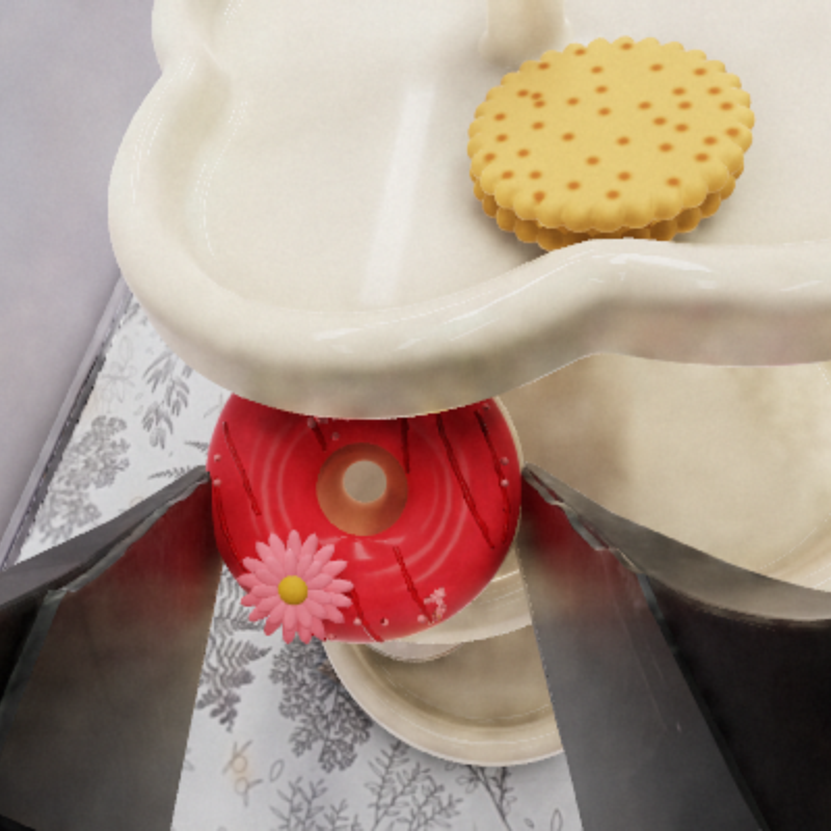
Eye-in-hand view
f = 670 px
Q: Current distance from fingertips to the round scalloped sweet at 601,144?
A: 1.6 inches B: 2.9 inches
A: B
